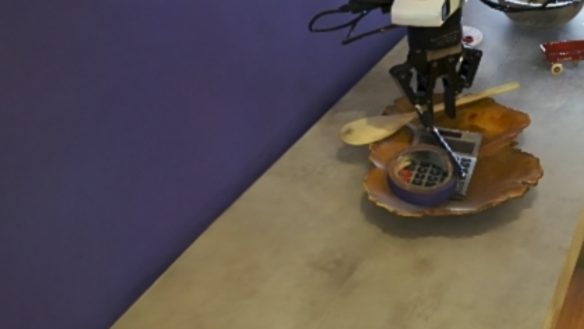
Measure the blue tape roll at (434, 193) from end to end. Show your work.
True span ≈ 9.4 cm
Endpoints: (387, 174), (458, 174)
Apparent span = 458 - 387 = 71 px
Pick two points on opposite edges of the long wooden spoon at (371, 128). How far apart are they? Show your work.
True span ≈ 10.2 cm
Endpoints: (338, 134), (406, 123)
Apparent span = √((406 - 338)² + (134 - 123)²) = 69 px
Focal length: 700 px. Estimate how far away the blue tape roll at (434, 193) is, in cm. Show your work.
Depth = focal length × true span / apparent span = 700 × 9.4 / 71 = 92.7 cm
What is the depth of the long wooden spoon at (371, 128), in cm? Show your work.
Depth = focal length × true span / apparent span = 700 × 10.2 / 69 = 103.5 cm
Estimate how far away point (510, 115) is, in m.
1.05
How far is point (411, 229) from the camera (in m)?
0.91
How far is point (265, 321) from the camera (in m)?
0.78
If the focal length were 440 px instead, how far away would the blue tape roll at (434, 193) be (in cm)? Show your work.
Depth = focal length × true span / apparent span = 440 × 9.4 / 71 = 58.3 cm
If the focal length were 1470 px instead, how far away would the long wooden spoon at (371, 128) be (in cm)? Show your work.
Depth = focal length × true span / apparent span = 1470 × 10.2 / 69 = 217.3 cm
